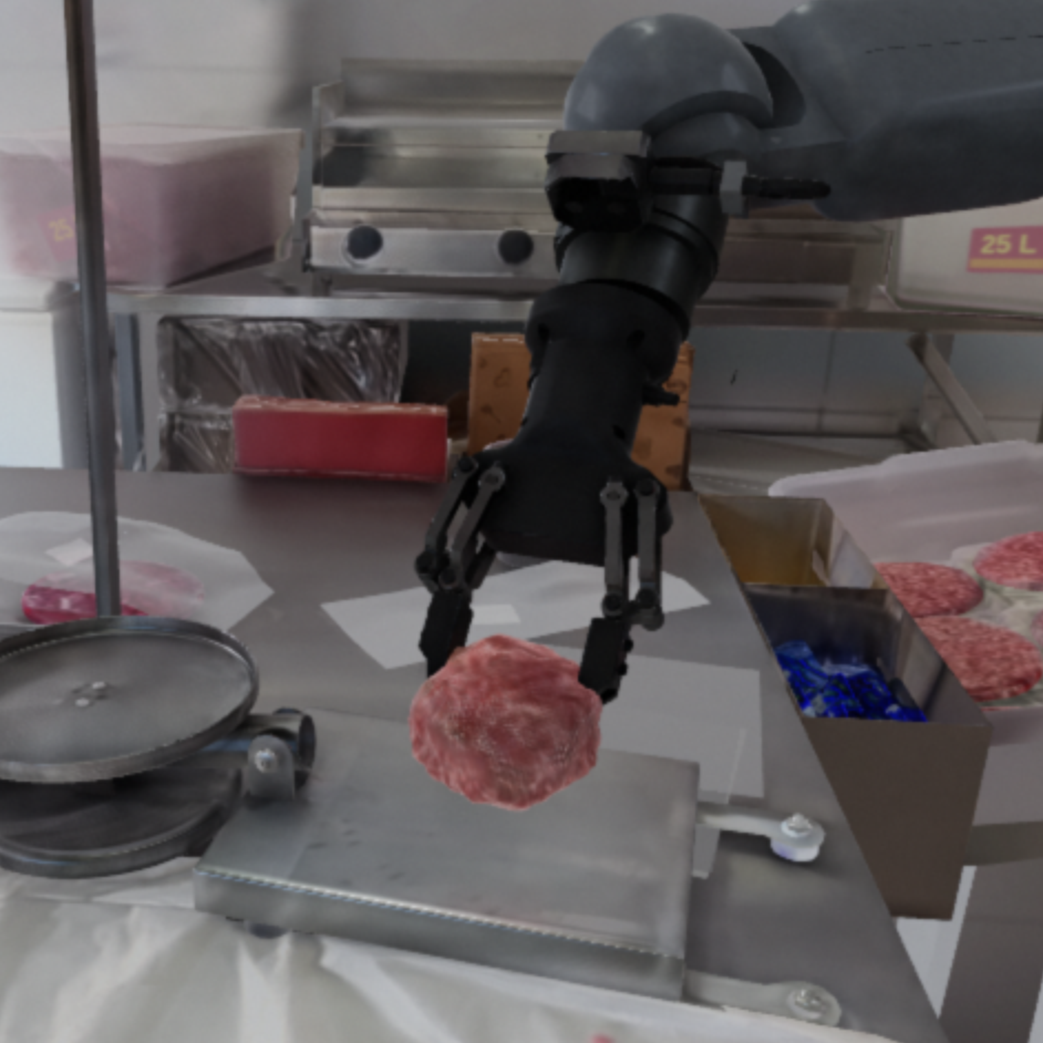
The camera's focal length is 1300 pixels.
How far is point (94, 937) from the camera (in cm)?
55.3
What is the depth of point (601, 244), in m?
0.566
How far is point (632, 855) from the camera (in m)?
0.563
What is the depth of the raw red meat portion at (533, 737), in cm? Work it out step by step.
True size ≈ 7.1 cm
Endpoints: (431, 677), (589, 771)
Apparent size = √((589 − 431)² + (771 − 677)²) = 184 px
Distance from the camera = focal length × true size ÷ apparent size = 1300 × 7.1 ÷ 184 = 50.2 cm
